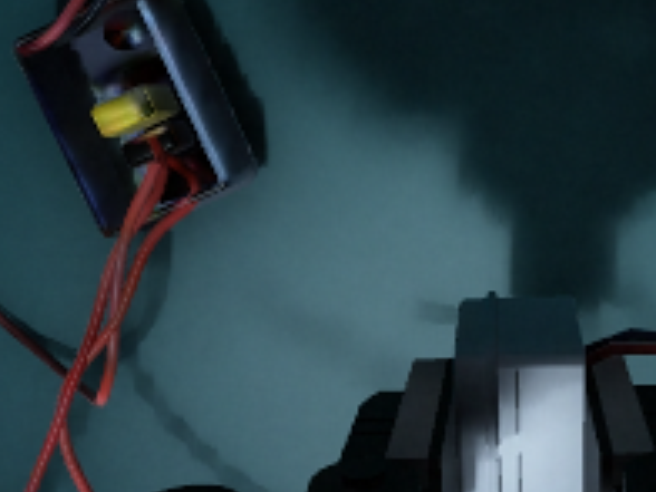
* **real distance the grey module @ x=500, y=473 to the open module @ x=128, y=41 (cm):** 11.1
* **depth reading for the surface at x=75, y=312 (cm):** 23.7
* **Euclidean distance the surface at x=292, y=463 to the surface at x=68, y=386 (cm):** 5.4
* **the surface at x=75, y=312 to the surface at x=162, y=249 straight line (cm):** 2.4
* **depth reading for the open module @ x=128, y=41 (cm):** 20.7
* **the grey module @ x=500, y=473 depth (from camera) (cm):** 14.3
